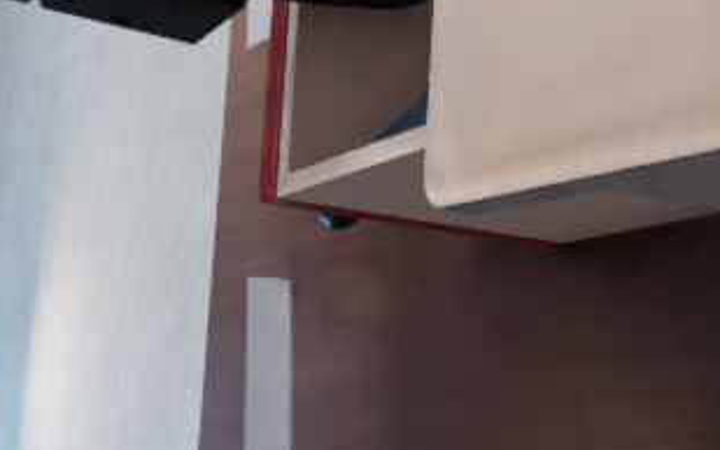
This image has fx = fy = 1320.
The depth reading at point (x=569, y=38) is 7.6 inches.
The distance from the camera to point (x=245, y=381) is 20.1 inches.
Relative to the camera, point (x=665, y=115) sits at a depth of 6.8 inches.
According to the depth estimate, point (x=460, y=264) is 15.4 inches from the camera.
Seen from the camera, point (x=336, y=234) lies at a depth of 18.2 inches.
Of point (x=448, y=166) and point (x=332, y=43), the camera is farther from point (x=332, y=43).
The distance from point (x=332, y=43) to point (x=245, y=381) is 8.8 inches.
